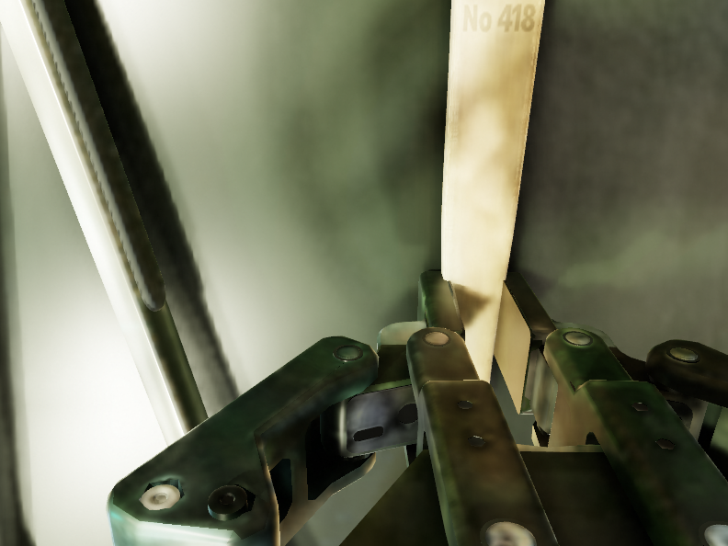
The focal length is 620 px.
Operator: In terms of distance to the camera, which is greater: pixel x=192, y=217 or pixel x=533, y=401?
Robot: Pixel x=192, y=217.
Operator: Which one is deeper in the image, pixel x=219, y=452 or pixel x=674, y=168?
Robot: Pixel x=674, y=168.
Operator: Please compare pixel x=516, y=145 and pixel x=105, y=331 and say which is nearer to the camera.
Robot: Pixel x=516, y=145.
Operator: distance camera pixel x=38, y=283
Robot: 6.7 inches.
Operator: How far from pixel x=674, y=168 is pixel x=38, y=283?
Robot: 6.8 inches.
